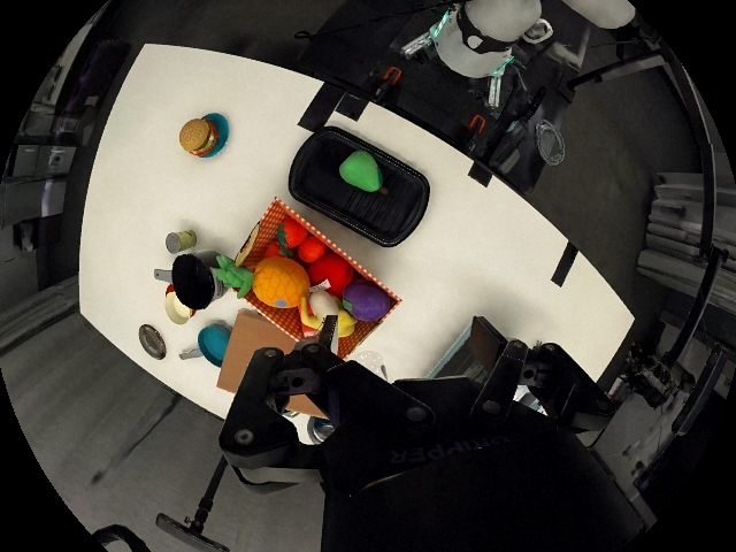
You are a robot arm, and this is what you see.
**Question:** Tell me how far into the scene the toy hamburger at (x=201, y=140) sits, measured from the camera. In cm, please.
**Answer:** 38.0 centimetres

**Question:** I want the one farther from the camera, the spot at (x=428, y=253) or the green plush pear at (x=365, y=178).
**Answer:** The spot at (x=428, y=253)

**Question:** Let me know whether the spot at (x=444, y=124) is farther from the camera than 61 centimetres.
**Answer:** No

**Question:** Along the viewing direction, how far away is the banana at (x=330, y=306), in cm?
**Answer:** 42.0 centimetres

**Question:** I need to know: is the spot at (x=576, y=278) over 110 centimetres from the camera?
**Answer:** No

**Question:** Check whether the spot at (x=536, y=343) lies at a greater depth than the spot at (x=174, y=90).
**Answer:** Yes

